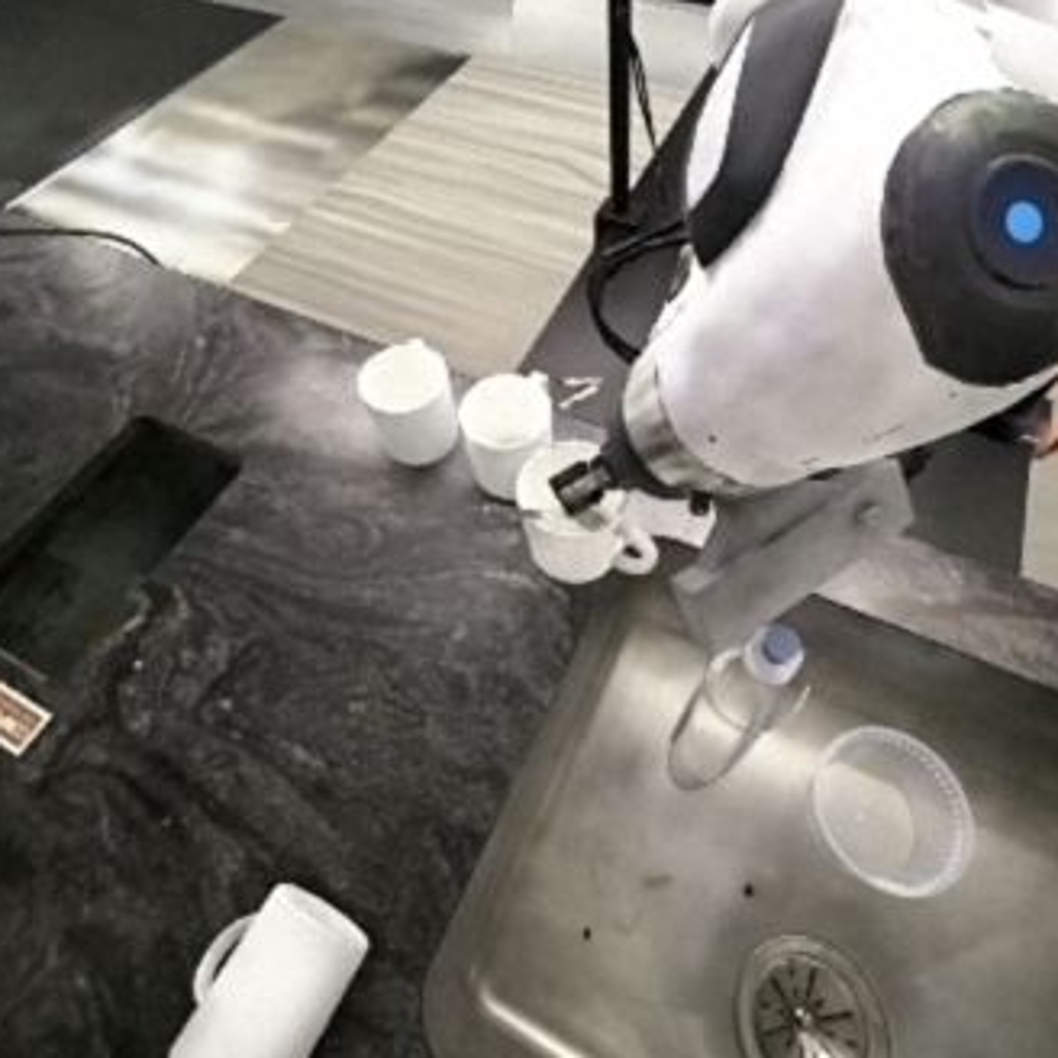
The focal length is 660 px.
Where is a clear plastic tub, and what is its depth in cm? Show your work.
Position in the image: (898, 846)
Edges: (858, 876), (929, 748)
Apparent size = sqrt((929 - 858)^2 + (876 - 748)^2) = 146 px
True size: about 12.7 cm
Distance = focal length * true size / apparent size = 660 * 12.7 / 146 = 57.4 cm
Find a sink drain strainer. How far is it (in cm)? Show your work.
Position in the image: (820, 1027)
Edges: (758, 1027), (863, 1027)
Apparent size = 863 - 758 = 105 px
True size: about 8.0 cm
Distance = focal length * true size / apparent size = 660 * 8.0 / 105 = 50.3 cm
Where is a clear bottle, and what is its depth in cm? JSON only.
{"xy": [743, 708], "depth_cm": 41.5}
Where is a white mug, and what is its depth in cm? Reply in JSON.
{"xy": [595, 553], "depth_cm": 47.3}
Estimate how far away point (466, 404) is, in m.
0.560
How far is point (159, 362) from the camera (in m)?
0.719
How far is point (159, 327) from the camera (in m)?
0.750
